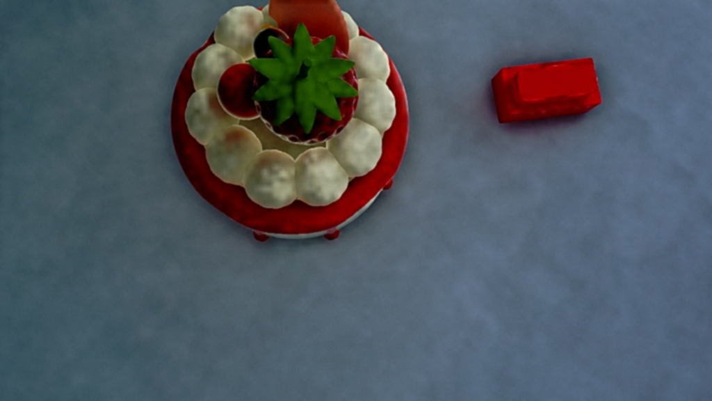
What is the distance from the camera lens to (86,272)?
15.7 cm

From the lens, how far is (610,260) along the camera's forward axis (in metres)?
0.170

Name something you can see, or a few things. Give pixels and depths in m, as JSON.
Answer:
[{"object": "red toy brick", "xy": [539, 97], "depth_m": 0.162}, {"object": "strawberry cake", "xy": [304, 106], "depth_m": 0.102}]

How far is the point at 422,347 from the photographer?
0.529ft

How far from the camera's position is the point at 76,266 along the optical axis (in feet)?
0.517

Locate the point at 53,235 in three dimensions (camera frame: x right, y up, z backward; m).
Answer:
(-0.094, -0.011, -0.158)

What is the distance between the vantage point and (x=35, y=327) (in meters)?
0.154

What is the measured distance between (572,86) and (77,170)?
0.159 metres

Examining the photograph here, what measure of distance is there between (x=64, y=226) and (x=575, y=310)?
0.165 meters

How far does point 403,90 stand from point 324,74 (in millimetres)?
46

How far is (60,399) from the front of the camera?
15.2cm

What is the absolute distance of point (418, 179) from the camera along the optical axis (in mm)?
169

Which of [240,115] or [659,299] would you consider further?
[659,299]

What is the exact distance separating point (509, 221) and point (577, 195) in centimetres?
2.5

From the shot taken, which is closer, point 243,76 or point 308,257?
point 243,76

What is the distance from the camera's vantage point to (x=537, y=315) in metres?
0.165

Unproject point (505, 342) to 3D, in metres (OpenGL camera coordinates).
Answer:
(0.048, -0.045, -0.163)
